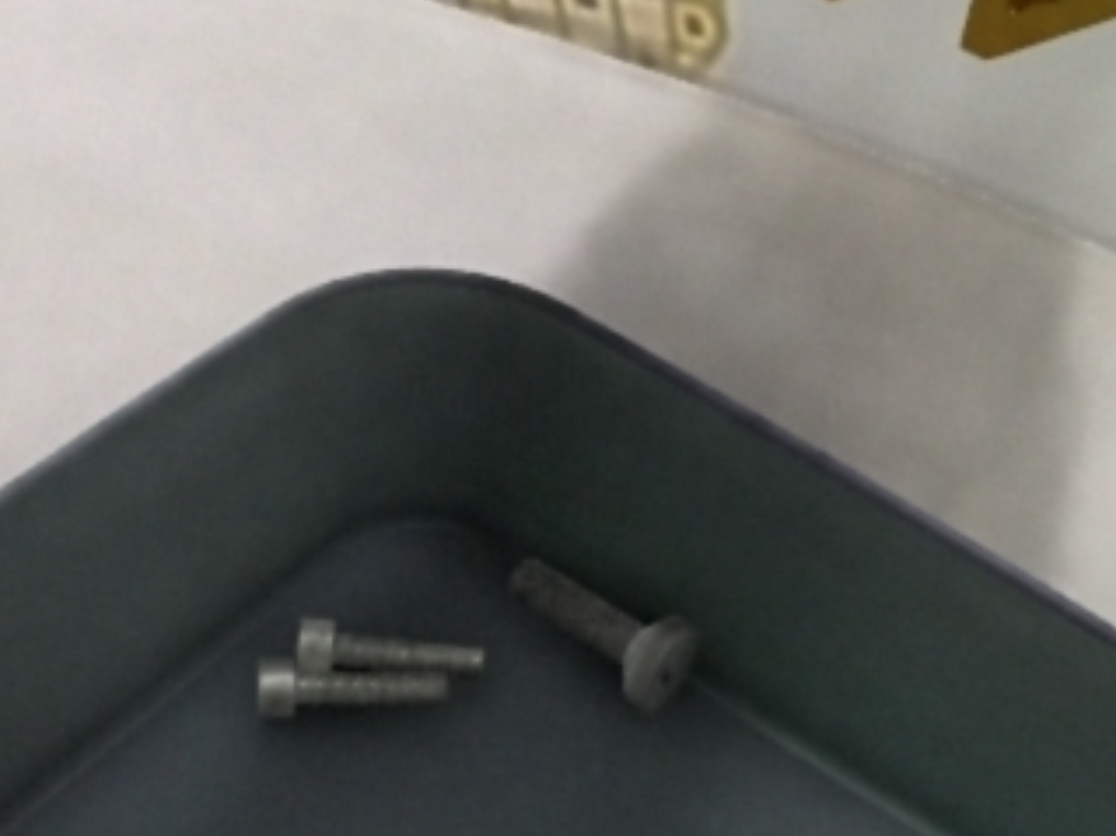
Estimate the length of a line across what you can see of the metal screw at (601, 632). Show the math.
Actual size ~ 2.8 cm
Edges: (507, 585), (685, 675)
Size in the image = sqrt((685 - 507)**2 + (675 - 585)**2) = 199 px
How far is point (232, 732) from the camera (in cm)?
13.4
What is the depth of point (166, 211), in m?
0.217
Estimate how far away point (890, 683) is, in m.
0.129
